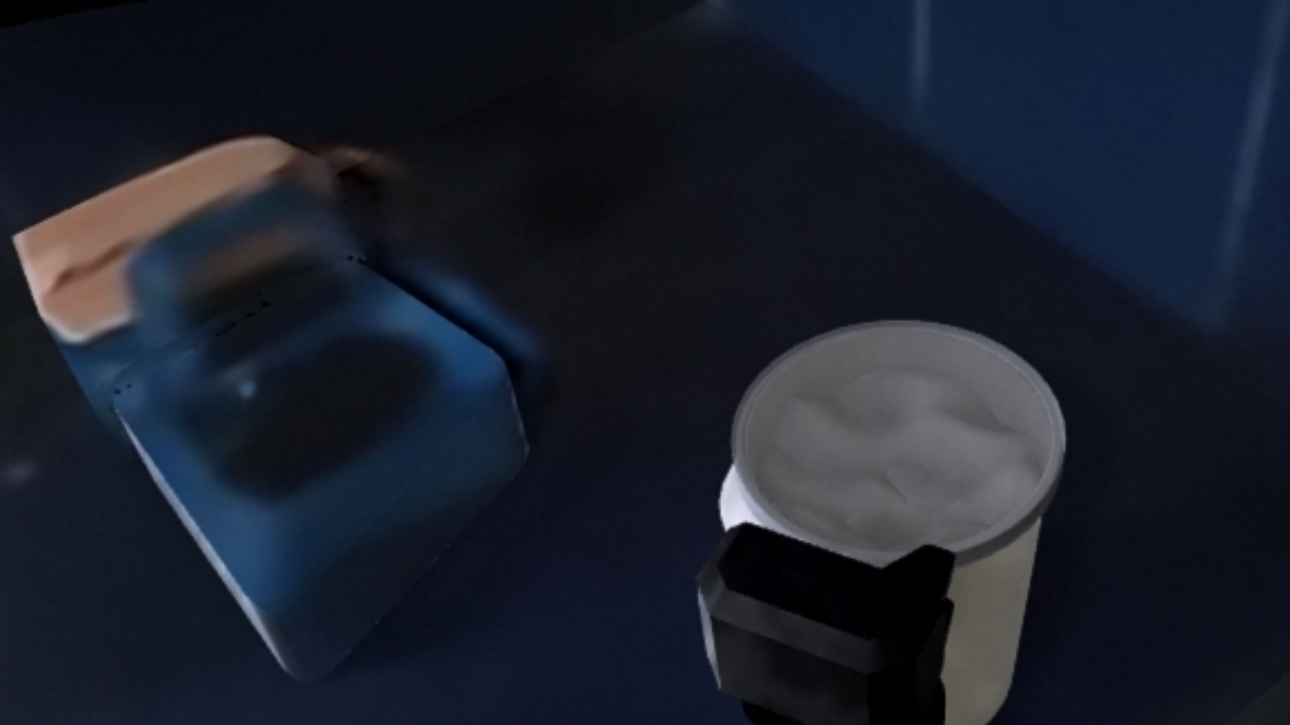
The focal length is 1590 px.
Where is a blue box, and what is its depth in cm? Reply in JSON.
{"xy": [397, 408], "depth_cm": 68.6}
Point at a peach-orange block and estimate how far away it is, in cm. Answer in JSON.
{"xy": [145, 270], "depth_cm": 68.8}
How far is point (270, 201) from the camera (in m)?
0.712
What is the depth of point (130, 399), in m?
0.694
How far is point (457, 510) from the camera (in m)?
0.696
